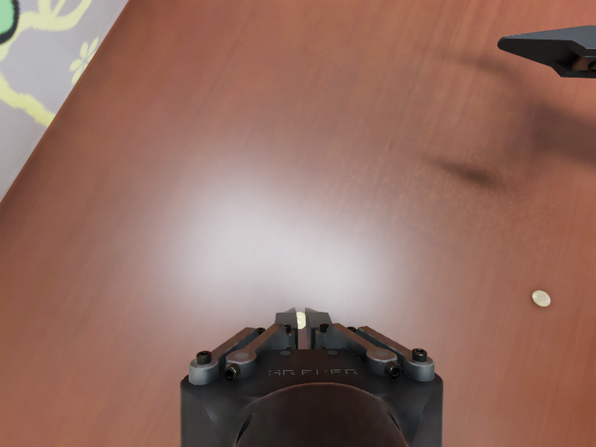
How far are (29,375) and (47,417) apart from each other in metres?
0.038

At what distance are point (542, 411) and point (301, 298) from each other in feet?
0.734

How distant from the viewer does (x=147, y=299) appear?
273mm

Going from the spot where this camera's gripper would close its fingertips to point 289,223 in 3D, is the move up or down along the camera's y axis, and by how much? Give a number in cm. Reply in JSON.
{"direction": "up", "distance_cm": 6.3}

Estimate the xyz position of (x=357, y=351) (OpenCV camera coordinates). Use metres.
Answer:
(0.024, 0.052, 0.127)

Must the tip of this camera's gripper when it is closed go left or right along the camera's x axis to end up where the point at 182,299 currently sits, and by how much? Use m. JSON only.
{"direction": "left", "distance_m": 0.102}

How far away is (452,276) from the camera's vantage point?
285mm

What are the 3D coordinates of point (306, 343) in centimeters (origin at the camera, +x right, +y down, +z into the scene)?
(0.7, 10.3, 27.0)

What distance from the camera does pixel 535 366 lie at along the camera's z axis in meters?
0.272

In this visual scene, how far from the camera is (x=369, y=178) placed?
0.301 meters

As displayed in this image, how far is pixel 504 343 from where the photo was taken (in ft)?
0.901

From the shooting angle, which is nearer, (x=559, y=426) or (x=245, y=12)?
(x=559, y=426)

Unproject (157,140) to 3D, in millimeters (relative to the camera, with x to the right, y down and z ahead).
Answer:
(-136, -80, 302)

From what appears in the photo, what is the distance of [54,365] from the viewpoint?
26.1 centimetres

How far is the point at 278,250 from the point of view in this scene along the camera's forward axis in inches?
11.22

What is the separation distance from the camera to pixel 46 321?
267mm

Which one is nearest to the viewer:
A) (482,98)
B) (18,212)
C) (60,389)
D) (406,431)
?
(406,431)

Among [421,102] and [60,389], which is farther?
[421,102]

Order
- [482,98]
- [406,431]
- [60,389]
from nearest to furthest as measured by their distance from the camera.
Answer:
[406,431] < [60,389] < [482,98]

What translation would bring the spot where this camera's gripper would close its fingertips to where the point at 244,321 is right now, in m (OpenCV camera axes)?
(-0.047, 0.021, 0.044)

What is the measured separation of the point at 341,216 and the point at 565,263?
21.1 centimetres

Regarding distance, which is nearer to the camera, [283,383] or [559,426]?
[283,383]

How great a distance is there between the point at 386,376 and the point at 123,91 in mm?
341

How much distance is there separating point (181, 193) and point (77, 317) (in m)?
0.136

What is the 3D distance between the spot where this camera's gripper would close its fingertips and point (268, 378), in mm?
117

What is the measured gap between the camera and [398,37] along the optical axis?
0.333 metres

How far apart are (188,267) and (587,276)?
1.192 ft
